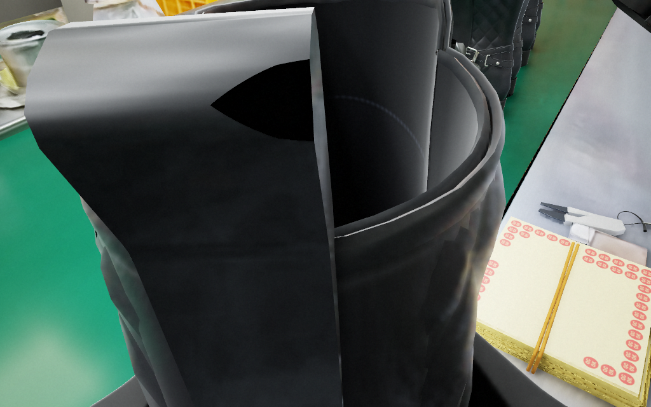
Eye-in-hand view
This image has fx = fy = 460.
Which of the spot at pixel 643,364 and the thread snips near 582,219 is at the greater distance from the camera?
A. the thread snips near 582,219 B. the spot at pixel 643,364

A

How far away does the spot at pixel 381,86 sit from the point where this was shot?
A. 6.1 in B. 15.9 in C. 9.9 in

A

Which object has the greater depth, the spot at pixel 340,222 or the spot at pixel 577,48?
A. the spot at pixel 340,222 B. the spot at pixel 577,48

B

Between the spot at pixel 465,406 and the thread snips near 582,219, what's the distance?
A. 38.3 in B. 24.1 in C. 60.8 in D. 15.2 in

B

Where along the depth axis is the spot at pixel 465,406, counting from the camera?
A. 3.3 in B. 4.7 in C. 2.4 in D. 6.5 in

C

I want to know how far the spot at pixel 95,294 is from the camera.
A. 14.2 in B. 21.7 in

B

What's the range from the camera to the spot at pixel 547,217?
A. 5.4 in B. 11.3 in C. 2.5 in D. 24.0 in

D

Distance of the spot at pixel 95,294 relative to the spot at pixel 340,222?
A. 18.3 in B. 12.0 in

A

